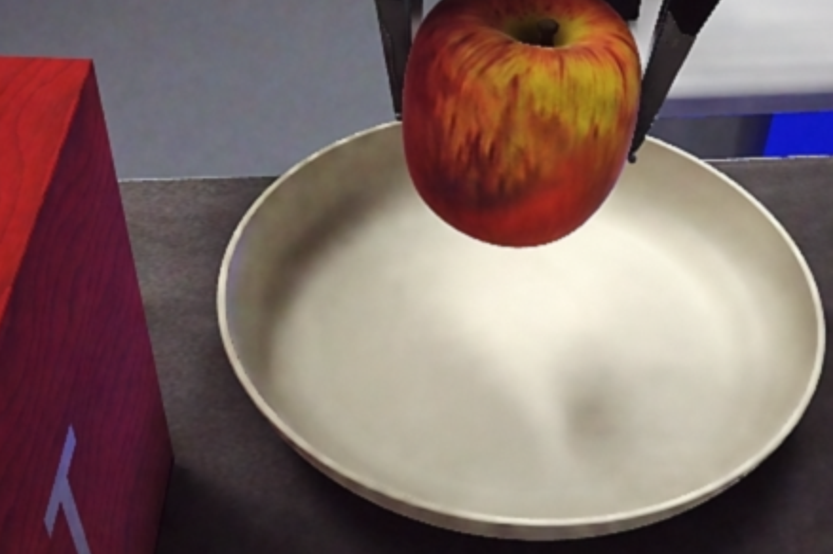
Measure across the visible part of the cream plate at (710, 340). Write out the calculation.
Actual size ≈ 19.7 cm
Opposite edges: (218, 316), (823, 352)
Size in the image = √((823 − 218)² + (352 − 316)²) = 606 px
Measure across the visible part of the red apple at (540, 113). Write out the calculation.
Actual size ≈ 6.6 cm
Opposite edges: (402, 90), (635, 129)
Size in the image = √((635 − 402)² + (129 − 90)²) = 236 px
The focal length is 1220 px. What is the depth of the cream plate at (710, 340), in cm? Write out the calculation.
Depth = focal length × actual size / size in the image = 1220 × 19.7 / 606 = 39.7 cm
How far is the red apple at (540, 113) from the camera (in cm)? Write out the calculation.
Depth = focal length × actual size / size in the image = 1220 × 6.6 / 236 = 34.1 cm
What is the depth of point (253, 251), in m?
0.41
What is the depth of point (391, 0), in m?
0.34
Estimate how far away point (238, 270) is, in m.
0.40
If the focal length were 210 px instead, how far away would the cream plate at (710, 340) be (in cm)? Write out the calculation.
Depth = focal length × actual size / size in the image = 210 × 19.7 / 606 = 6.8 cm
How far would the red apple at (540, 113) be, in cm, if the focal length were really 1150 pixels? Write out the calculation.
Depth = focal length × actual size / size in the image = 1150 × 6.6 / 236 = 32.2 cm
